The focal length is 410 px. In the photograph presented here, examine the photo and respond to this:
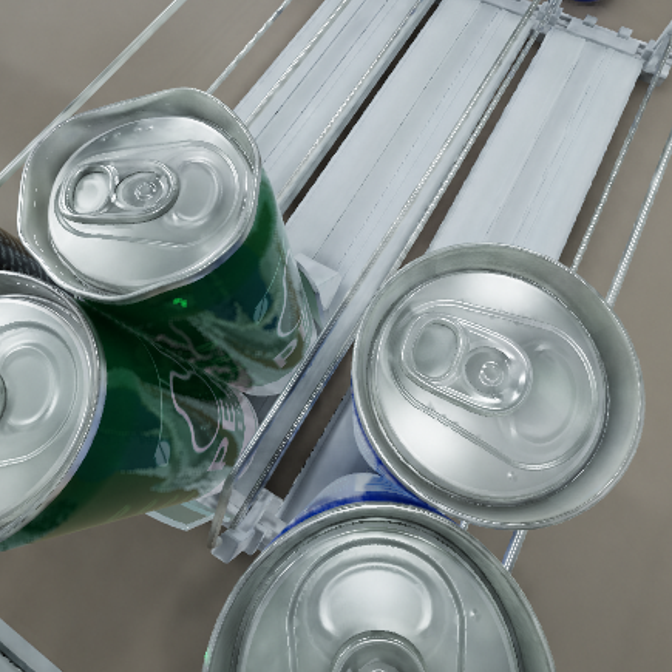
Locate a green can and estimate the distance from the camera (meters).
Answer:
(141,195), 0.087 meters

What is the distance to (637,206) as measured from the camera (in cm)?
23.6

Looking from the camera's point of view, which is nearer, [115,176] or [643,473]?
[115,176]

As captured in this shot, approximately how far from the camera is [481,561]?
68mm

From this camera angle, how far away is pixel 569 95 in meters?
0.249

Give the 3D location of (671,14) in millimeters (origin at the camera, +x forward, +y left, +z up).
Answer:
(278, -247, 236)

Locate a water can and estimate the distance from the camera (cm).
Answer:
(481, 331), 7.6 cm

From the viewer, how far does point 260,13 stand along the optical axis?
29.4 centimetres

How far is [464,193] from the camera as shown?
233mm

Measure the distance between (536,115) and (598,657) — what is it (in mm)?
285

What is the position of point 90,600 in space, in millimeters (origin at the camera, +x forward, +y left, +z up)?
(194, 108, -117)

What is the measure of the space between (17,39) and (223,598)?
1.280ft

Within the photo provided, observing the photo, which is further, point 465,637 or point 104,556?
point 104,556

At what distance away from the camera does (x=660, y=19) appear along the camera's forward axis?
10.93 inches

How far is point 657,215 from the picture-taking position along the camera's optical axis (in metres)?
0.234

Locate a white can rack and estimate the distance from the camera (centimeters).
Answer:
(369, 169), 24.0 centimeters

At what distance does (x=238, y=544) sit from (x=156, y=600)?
0.066m

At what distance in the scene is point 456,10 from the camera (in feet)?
0.898

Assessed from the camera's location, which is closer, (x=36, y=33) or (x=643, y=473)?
(x=643, y=473)

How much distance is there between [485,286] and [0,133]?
1.103 feet
